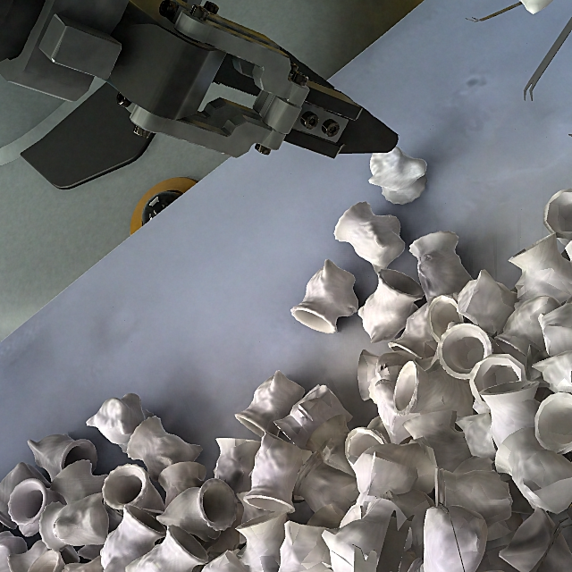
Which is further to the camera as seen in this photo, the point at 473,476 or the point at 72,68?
the point at 473,476

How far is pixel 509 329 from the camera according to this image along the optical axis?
0.554 meters

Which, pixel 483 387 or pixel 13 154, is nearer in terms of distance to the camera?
pixel 483 387

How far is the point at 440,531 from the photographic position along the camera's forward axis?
494 millimetres

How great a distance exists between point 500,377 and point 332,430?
9.0 centimetres

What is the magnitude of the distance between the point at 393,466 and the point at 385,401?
0.050m

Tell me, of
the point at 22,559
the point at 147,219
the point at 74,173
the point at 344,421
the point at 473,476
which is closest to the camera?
the point at 473,476

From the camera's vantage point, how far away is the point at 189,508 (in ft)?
1.956

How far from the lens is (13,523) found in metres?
0.676

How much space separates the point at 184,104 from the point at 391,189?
28.3 cm

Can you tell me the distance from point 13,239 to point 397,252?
0.447m

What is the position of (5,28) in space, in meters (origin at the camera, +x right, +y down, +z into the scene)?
(-0.079, -0.073, 0.355)

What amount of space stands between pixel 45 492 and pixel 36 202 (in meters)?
0.396

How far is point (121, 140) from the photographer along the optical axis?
977 millimetres

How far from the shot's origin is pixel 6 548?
2.159 ft

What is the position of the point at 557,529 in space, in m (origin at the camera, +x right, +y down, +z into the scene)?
(0.106, 0.095, 0.489)

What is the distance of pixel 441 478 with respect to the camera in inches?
20.07

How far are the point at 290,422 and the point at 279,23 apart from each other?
44.0cm

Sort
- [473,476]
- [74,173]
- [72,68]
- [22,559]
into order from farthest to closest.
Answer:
[74,173], [22,559], [473,476], [72,68]

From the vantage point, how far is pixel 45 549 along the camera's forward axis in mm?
646

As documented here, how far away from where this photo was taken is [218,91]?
959mm

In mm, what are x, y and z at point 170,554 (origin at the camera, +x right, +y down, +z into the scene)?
(-54, 125, 583)
